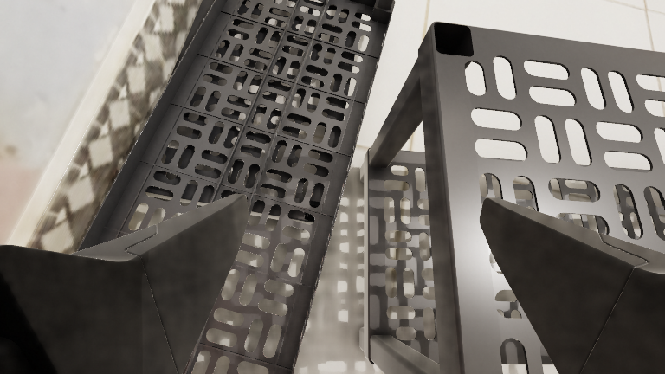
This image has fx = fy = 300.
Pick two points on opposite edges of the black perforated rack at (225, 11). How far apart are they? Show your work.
Real size ≈ 22.7 cm
Edges: (134, 144), (341, 201)
Apparent size = √((341 − 134)² + (201 − 144)²) = 215 px
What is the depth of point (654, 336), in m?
0.053
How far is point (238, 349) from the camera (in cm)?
27.8
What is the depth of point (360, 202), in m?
0.379
